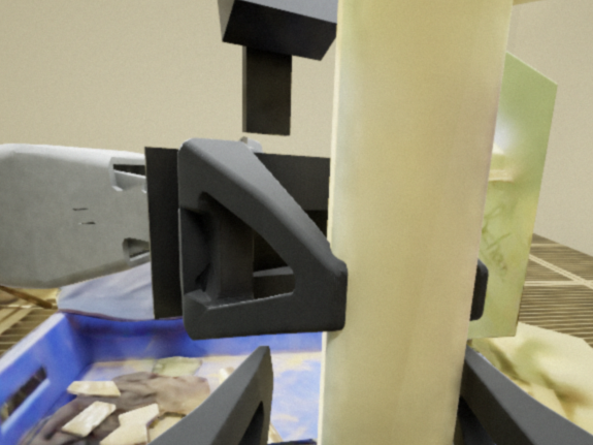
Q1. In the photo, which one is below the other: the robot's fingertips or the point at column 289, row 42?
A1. The robot's fingertips.

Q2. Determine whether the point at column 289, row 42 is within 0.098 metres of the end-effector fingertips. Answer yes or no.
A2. No.

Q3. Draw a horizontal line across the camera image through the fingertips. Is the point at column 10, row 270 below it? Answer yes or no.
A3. No.

